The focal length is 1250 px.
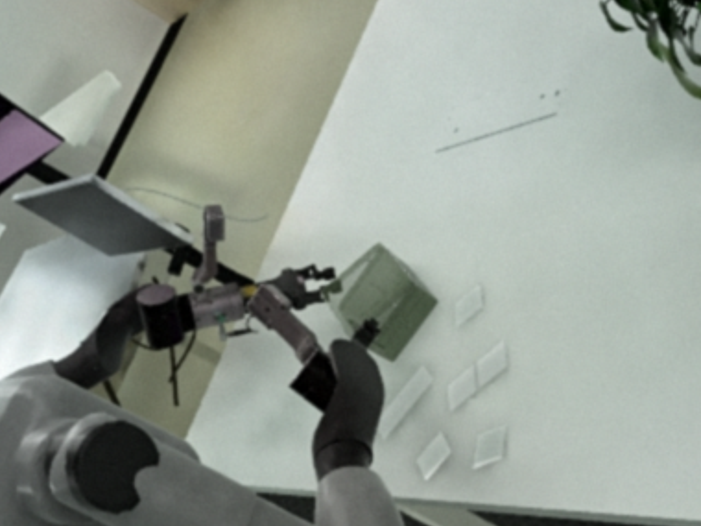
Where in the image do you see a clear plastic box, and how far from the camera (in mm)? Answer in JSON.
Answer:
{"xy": [403, 316], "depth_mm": 1699}

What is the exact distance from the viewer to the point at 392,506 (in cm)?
127.0

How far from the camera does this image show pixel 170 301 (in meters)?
1.817

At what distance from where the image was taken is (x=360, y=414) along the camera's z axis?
54.25 inches

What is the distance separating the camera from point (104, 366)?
71.43 inches

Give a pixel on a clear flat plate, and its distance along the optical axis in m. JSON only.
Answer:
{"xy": [491, 368], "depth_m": 1.542}

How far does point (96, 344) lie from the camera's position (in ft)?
5.953

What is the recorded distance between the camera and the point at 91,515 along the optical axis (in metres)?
1.131

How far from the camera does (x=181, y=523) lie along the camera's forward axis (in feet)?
3.681

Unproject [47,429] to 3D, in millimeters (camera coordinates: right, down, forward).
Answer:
(-289, 158, 1190)

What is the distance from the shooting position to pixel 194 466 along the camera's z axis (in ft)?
3.781

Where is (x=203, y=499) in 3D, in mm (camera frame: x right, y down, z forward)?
(-133, 215, 1131)
